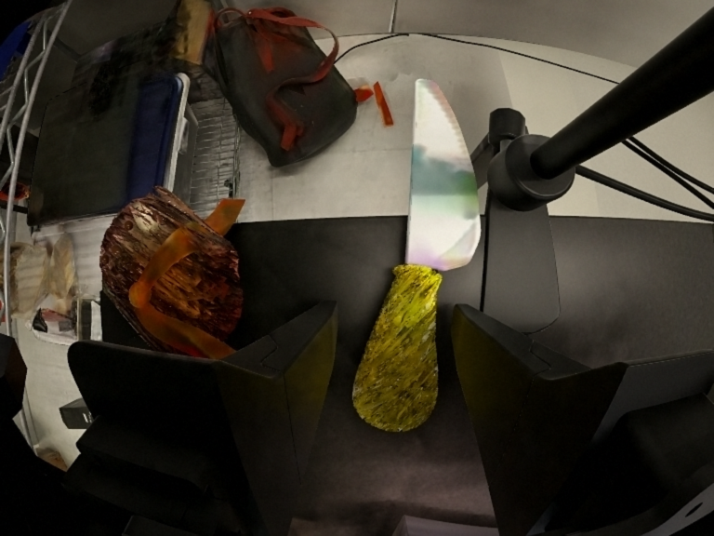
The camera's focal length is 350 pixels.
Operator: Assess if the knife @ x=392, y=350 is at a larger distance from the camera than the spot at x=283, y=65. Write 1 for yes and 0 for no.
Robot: 0
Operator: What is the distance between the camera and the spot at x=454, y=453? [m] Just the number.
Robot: 0.114
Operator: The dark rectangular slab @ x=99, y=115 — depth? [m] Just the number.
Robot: 0.571
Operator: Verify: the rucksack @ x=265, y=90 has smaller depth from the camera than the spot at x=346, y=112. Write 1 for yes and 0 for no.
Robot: 1
